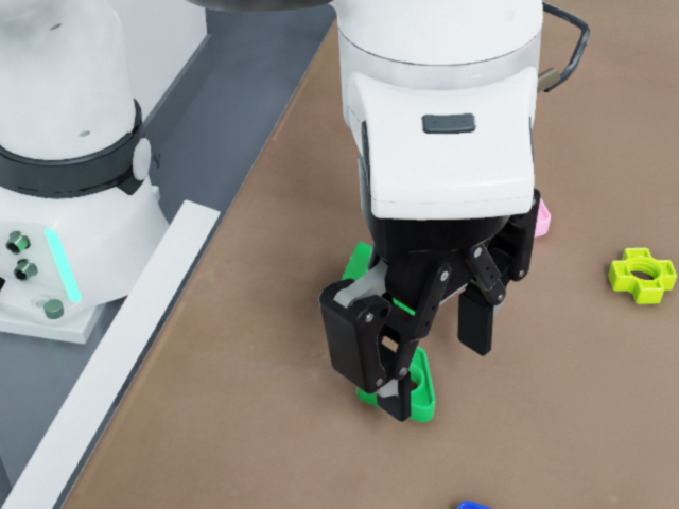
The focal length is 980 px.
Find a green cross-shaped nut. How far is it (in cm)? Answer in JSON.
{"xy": [642, 262], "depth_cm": 70.1}
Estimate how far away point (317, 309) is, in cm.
66.3
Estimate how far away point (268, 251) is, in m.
0.70
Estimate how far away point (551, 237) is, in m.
0.73
